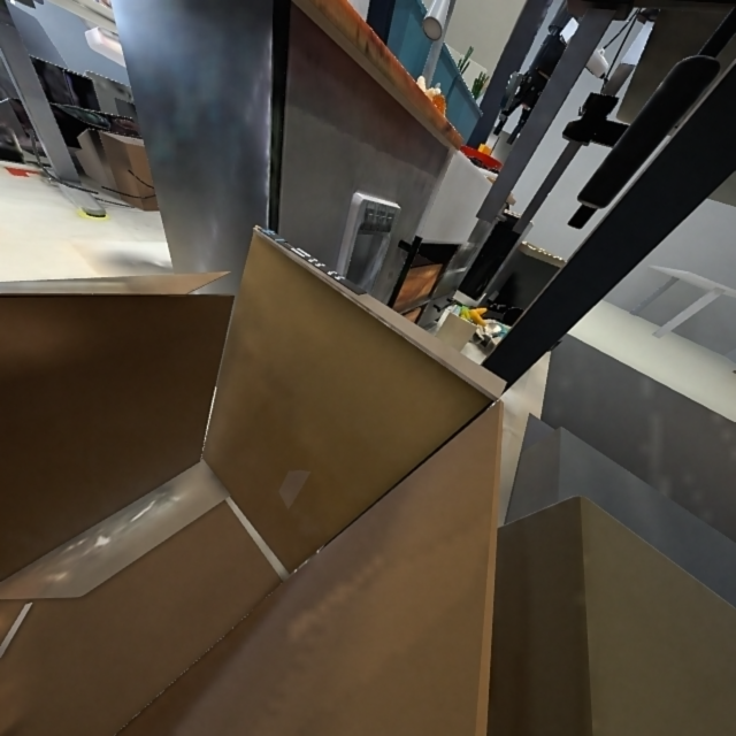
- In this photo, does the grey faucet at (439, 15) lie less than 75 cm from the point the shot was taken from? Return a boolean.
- true
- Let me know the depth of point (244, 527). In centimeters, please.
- Estimated at 37.7 cm.
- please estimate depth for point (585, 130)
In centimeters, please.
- Point (585, 130) sits about 33.1 cm away.
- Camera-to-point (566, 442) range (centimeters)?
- Maybe 56.4 cm.
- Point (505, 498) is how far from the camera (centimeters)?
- Looks like 57.1 cm.
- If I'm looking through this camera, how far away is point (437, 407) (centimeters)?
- Roughly 16.1 cm.
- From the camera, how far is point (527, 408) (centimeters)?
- I'd say 89.0 cm.
